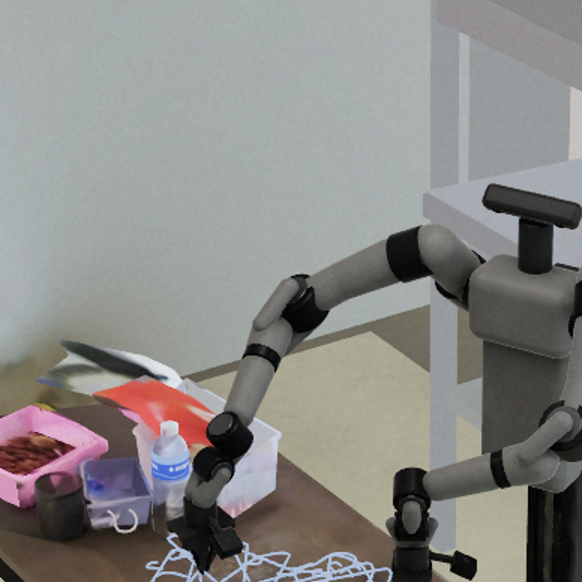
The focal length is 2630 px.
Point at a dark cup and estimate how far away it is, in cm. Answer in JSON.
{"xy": [60, 494], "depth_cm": 478.2}
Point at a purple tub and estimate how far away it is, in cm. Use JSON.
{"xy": [116, 482], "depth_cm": 488.5}
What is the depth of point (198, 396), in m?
5.027
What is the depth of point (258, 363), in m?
4.481
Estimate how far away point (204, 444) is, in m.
4.834
